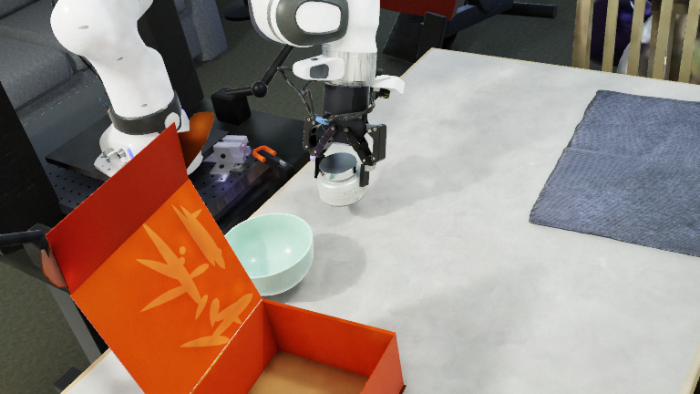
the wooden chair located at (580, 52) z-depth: 188.7 cm
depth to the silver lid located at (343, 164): 123.4 cm
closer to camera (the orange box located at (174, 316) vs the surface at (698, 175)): The orange box located at (174, 316)
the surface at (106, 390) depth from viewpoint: 106.2 cm
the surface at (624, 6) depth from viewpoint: 227.1 cm
